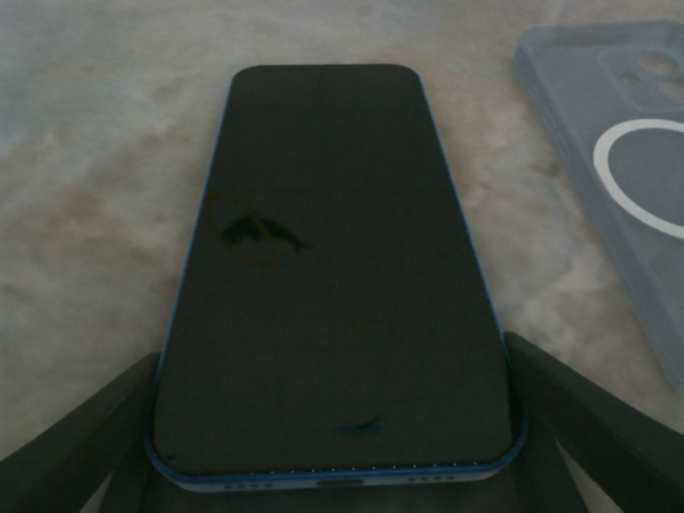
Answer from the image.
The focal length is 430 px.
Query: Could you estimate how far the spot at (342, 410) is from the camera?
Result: ~80mm
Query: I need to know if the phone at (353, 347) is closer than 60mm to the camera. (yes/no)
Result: no
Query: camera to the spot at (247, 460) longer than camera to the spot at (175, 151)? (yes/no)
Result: no
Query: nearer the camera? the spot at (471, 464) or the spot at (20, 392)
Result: the spot at (471, 464)
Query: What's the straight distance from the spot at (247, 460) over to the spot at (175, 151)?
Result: ~116mm
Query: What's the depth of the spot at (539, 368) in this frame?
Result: ~77mm
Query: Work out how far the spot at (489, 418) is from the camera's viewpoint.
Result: ~79mm
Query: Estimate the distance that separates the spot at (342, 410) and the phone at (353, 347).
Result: ~13mm
